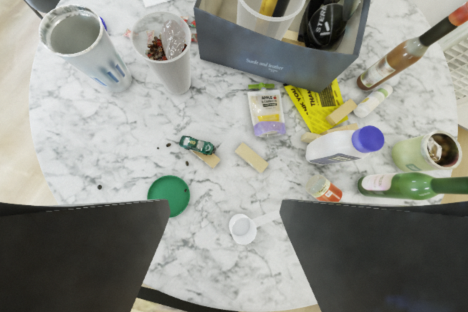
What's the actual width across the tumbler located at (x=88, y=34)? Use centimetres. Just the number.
8.6
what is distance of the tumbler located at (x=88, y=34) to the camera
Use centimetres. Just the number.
31.1
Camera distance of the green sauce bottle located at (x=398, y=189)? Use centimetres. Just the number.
28.4
